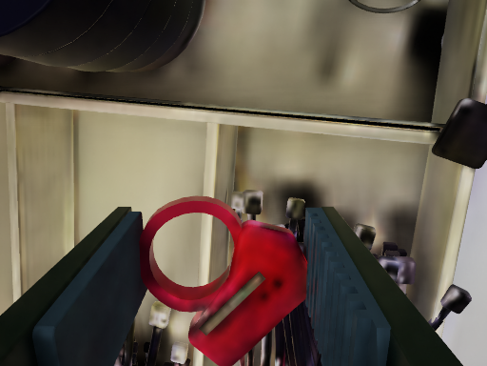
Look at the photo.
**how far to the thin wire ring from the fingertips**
13.6 cm.

